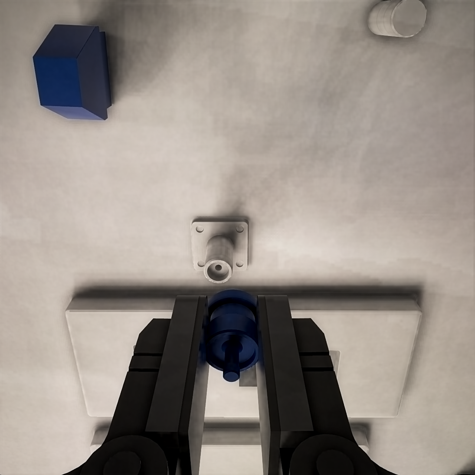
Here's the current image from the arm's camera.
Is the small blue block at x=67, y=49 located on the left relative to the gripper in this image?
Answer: yes
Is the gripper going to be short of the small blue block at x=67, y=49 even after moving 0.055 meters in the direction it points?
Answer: no
